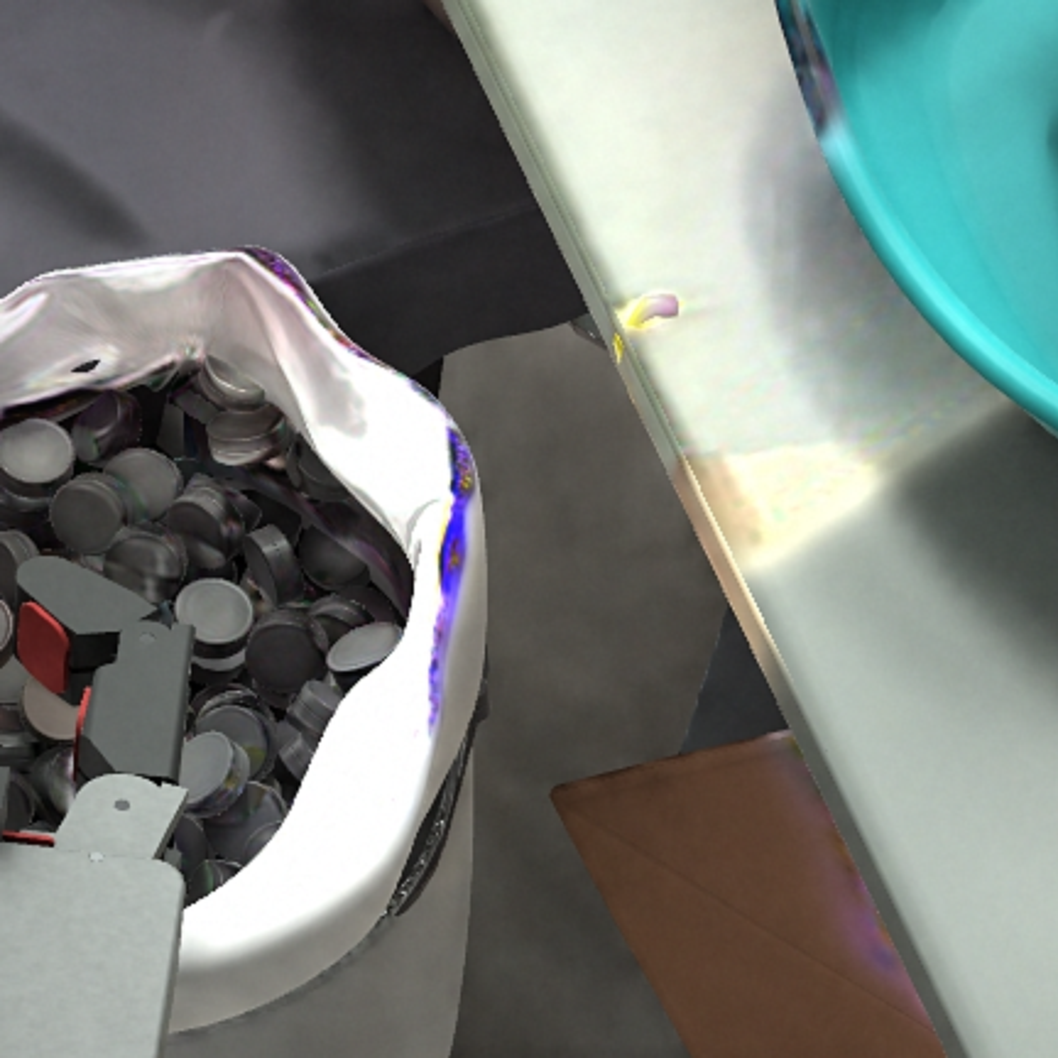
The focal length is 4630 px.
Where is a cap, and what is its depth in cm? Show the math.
Pixel: (23, 466)
Opposite edges: (37, 419), (37, 498)
Size in the image = 498 − 419 = 79 px
Actual size ≈ 3.5 cm
Distance = focal length × actual size / size in the image = 4630 × 3.5 / 79 = 205.1 cm
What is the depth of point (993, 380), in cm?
168.2
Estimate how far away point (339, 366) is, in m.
1.91
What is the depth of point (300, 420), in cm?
194.3
